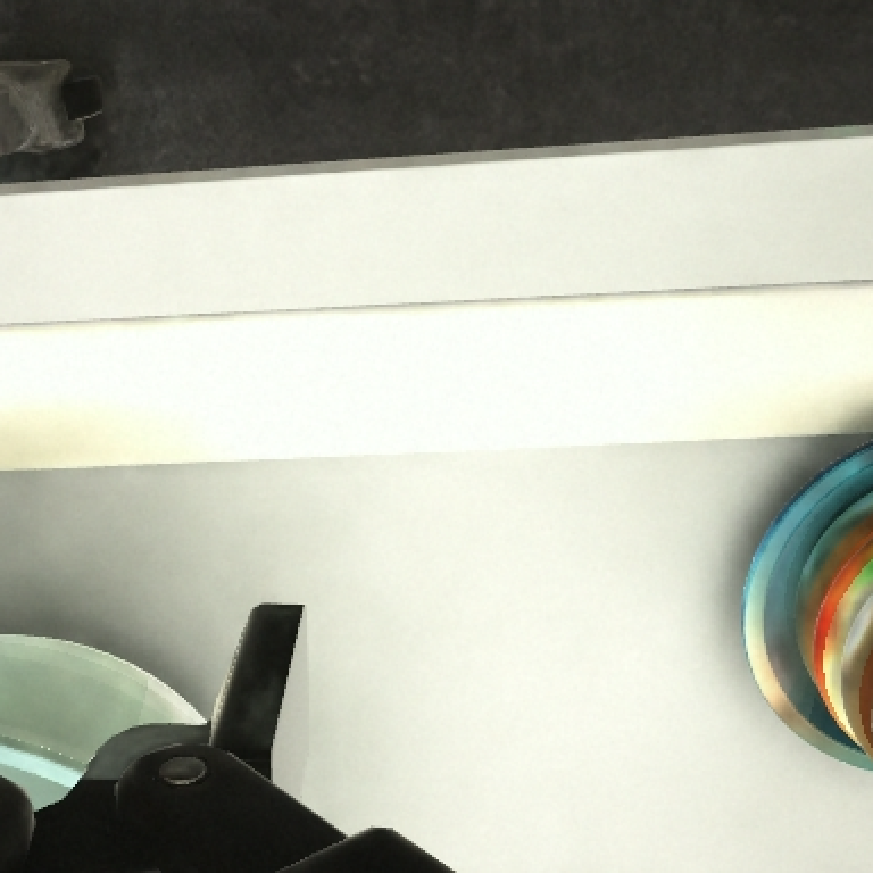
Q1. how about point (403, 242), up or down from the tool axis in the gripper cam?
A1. up

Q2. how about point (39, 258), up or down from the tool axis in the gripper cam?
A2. up

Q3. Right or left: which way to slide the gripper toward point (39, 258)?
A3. left

